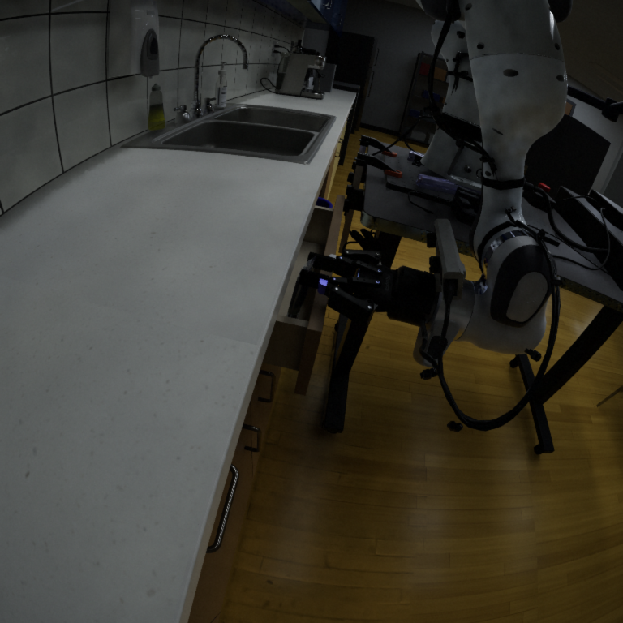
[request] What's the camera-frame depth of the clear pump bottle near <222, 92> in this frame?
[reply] 112.3 cm
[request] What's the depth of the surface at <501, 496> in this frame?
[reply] 99.7 cm
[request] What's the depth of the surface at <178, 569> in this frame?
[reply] 15.5 cm
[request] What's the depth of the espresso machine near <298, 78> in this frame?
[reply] 164.9 cm
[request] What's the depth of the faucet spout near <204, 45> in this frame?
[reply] 82.2 cm
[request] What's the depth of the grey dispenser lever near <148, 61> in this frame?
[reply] 58.6 cm
